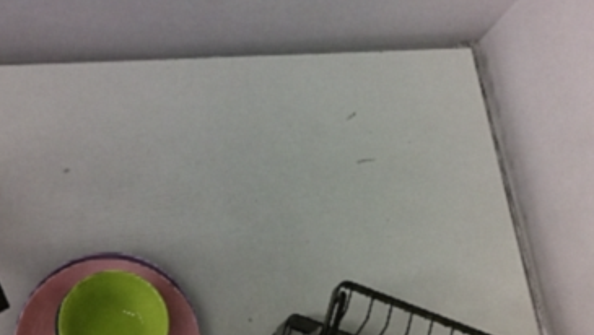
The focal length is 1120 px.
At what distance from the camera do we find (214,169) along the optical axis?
1.370 meters

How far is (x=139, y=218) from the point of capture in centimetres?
132.4

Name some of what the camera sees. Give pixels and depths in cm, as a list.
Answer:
- green bowl (104, 326): 120.3 cm

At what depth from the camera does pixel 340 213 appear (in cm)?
139.5

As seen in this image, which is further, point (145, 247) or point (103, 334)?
point (145, 247)

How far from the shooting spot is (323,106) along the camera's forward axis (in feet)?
4.726

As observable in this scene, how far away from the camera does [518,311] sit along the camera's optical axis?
4.637 feet

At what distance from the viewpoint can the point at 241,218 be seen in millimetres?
1358

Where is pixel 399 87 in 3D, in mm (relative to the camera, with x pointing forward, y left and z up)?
(1481, -136, 107)

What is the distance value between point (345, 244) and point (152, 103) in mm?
295

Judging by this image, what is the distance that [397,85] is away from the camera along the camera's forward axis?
148.1cm

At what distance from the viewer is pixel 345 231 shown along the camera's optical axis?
1.388m

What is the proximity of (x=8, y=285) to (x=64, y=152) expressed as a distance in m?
0.171

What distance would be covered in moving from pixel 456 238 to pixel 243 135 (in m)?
0.302

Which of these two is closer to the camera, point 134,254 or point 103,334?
point 103,334

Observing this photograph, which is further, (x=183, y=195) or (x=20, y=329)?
(x=183, y=195)

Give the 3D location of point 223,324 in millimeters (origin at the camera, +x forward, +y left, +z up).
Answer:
(1306, 85, -183)

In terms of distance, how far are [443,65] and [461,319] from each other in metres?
0.351
